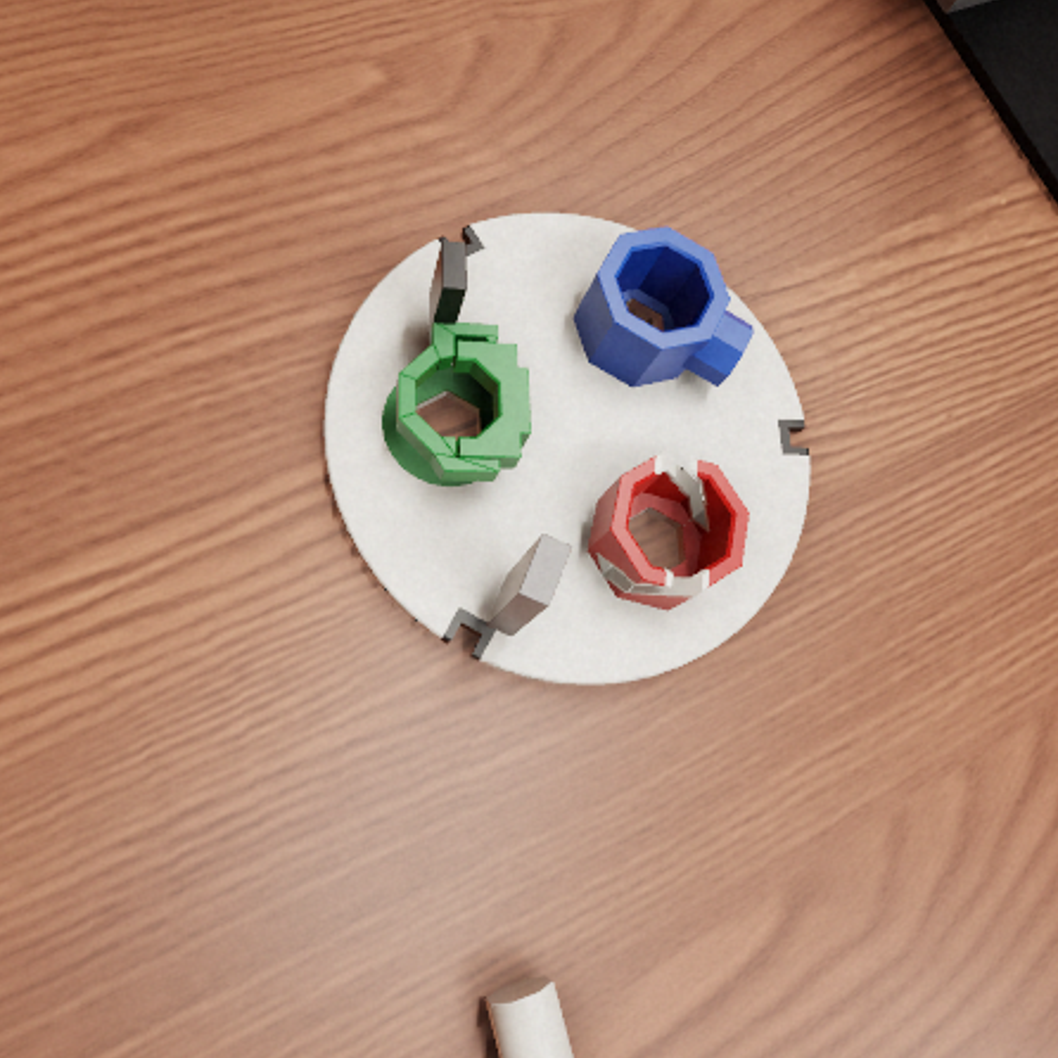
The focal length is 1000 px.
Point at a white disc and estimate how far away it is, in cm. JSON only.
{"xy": [513, 518], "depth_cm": 28.5}
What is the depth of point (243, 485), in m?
0.276
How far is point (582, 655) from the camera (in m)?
0.277
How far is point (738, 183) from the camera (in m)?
0.350
